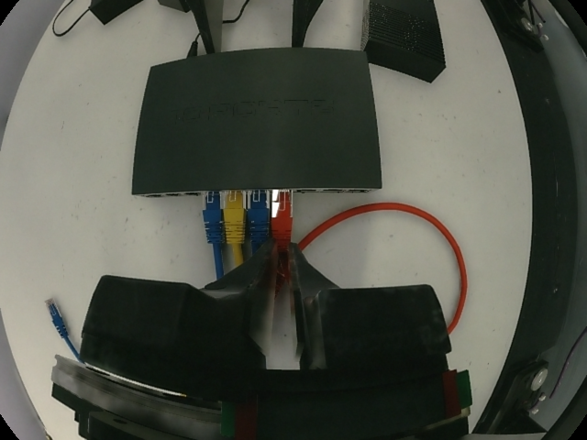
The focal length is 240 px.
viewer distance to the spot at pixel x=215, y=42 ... 13.9 cm.
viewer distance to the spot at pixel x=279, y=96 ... 13.5 cm.
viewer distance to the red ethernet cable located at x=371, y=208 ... 15.5 cm.
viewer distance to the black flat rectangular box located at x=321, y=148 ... 13.5 cm.
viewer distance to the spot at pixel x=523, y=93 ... 16.3 cm.
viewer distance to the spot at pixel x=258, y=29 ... 16.1 cm.
